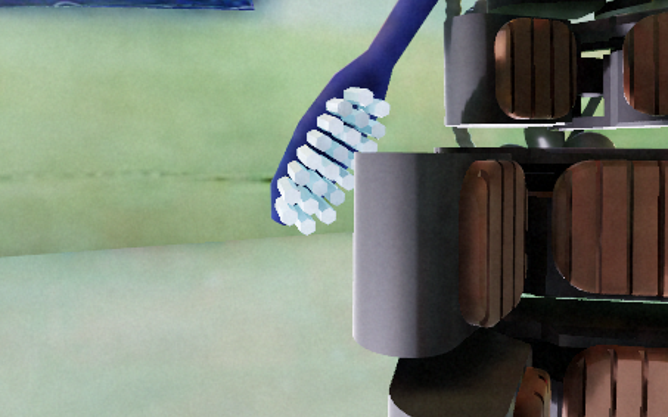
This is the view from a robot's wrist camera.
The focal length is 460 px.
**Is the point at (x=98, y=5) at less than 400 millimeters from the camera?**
Yep

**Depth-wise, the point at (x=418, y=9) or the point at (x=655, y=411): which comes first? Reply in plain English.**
Of the point at (x=418, y=9) and the point at (x=655, y=411), the camera is closer to the point at (x=655, y=411).

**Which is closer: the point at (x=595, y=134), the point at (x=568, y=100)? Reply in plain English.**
In this photo, of the point at (x=595, y=134) and the point at (x=568, y=100), the one closer to the camera is the point at (x=568, y=100).

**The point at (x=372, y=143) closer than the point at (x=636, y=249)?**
Nope

